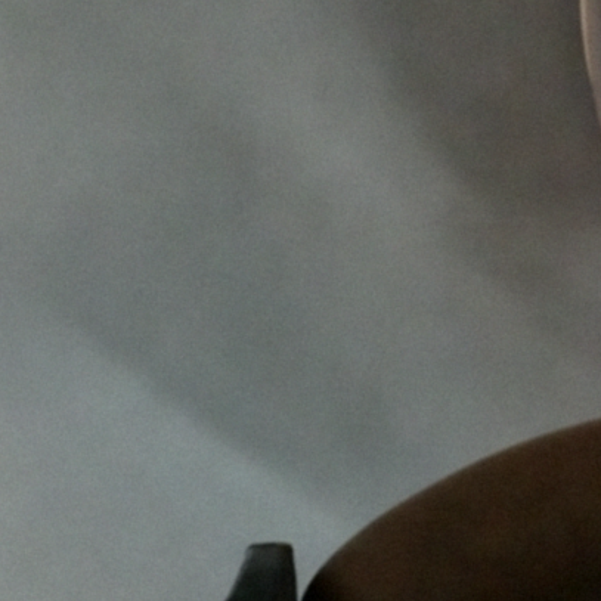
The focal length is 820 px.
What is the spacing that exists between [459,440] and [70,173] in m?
0.124

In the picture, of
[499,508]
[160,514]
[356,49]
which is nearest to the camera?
[499,508]

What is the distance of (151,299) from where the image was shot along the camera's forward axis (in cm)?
21.0

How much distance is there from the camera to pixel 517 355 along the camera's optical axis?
0.215 m

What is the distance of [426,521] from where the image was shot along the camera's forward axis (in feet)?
0.326

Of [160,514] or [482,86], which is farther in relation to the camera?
[160,514]

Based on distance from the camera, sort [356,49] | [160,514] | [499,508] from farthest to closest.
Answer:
[160,514], [356,49], [499,508]

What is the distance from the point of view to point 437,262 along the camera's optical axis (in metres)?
0.206

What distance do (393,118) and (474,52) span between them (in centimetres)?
2.2

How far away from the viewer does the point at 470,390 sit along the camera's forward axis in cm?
21.9

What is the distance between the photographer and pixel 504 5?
0.185 m

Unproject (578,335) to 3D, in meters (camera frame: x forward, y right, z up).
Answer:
(0.213, 0.071, -0.009)

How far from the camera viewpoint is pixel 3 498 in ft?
0.767

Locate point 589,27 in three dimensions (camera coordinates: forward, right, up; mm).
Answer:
(117, 39, 37)

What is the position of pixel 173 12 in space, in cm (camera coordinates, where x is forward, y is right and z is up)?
(18.5, -2.8, 6.3)

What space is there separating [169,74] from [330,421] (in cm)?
9.8

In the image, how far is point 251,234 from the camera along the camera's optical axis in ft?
0.668

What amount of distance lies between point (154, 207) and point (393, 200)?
0.058 meters

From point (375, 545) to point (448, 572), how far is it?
12mm

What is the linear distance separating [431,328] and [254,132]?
67mm

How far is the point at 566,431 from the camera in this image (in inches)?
4.01

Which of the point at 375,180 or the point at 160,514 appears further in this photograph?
the point at 160,514
